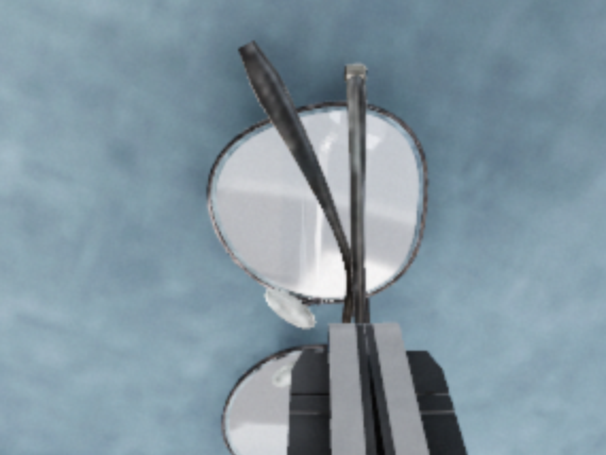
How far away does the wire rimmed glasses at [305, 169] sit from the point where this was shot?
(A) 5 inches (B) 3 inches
A
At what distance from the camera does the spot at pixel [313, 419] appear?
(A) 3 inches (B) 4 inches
B
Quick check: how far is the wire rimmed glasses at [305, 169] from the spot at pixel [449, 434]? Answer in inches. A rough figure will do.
2 inches
